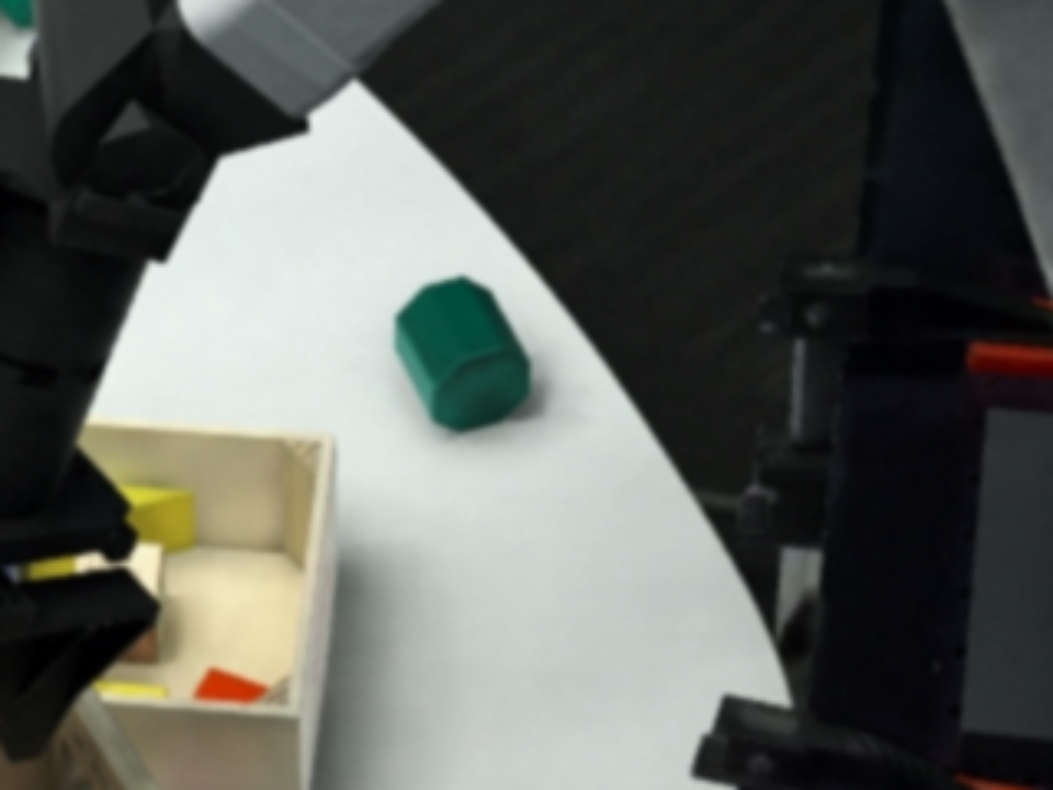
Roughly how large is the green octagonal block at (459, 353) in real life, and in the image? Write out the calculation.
Real size ≈ 5.7 cm
Edges: (423, 286), (499, 424)
Size in pixels = √((499 − 423)² + (424 − 286)²) = 158 px
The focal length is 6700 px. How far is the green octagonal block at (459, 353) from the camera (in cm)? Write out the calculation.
Distance = focal length × real size / size in pixels = 6700 × 5.7 / 158 = 241.7 cm
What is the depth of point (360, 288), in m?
2.464
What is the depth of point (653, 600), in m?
2.354
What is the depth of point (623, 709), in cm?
231.7
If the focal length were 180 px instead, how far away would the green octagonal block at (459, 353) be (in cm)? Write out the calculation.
Distance = focal length × real size / size in pixels = 180 × 5.7 / 158 = 6.5 cm
